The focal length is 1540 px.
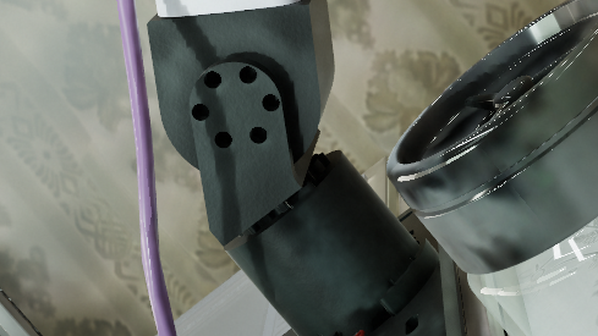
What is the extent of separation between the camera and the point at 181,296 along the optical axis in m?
0.99

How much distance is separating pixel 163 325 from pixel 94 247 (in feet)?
1.44

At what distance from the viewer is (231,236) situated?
0.59m

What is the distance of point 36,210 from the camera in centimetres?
98.4

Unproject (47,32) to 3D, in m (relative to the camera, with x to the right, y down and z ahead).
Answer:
(-0.156, -0.084, 0.953)

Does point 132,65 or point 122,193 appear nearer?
point 132,65

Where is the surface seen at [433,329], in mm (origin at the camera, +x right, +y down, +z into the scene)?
(48, 58, 556)

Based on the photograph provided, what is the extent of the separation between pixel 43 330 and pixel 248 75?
47.3 cm

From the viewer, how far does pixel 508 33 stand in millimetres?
934

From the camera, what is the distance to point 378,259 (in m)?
0.61

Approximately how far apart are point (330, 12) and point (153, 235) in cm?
41.6

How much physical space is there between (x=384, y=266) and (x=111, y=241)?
16.11 inches

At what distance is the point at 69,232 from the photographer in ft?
3.23

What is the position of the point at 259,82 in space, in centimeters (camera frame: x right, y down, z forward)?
(-1.5, -3.2, 57.1)

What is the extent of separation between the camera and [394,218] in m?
0.62

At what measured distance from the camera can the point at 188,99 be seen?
0.58 meters

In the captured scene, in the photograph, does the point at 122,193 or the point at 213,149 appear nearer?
the point at 213,149

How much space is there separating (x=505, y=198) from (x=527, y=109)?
1.7 centimetres

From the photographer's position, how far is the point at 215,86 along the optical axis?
0.58 m

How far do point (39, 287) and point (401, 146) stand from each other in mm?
720
